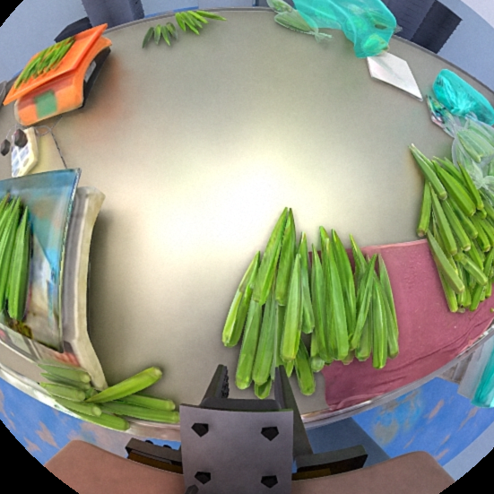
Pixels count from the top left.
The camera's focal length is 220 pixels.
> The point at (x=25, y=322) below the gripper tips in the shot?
no
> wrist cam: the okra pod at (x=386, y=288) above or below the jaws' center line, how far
2.4 centimeters up
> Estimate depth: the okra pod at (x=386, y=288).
about 30.1 centimeters
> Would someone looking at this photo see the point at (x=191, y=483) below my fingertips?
yes
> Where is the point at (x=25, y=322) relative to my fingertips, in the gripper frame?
31.3 centimeters to the left; 2.1 centimeters down; 3.2 centimeters forward
